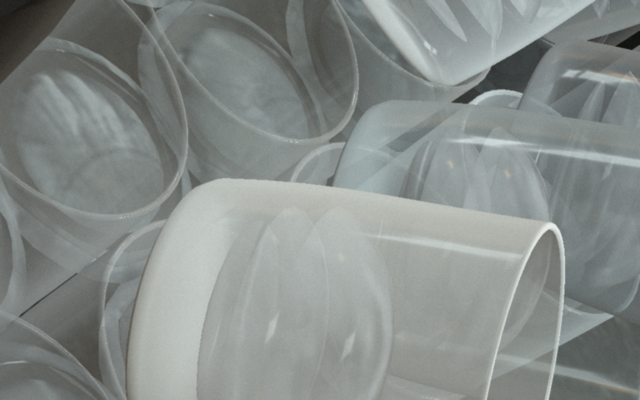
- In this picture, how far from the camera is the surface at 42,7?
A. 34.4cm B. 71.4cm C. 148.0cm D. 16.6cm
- D
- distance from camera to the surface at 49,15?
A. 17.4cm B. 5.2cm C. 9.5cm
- A
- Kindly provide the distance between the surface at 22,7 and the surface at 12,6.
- 0.1cm
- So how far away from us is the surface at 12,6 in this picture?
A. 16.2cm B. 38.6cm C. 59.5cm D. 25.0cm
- A
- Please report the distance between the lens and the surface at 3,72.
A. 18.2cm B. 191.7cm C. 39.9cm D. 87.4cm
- A
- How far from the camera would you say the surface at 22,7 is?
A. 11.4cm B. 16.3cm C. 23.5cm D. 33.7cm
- B
